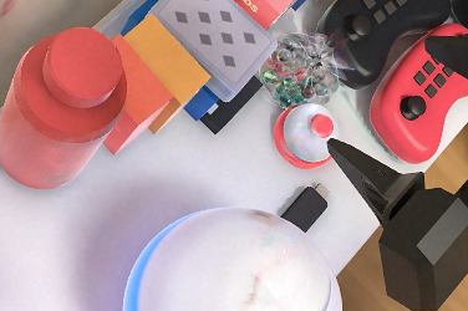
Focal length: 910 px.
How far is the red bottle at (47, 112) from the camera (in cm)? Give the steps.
Physical size ≈ 7.5 cm
Edges: (8, 90), (101, 142)
Apparent size = √((101 − 8)² + (142 − 90)²) = 107 px
Depth = focal length × physical size / apparent size = 910 × 7.5 / 107 = 63.8 cm
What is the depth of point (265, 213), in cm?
72.7
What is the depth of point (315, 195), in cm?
86.4
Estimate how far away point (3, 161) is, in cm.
75.5
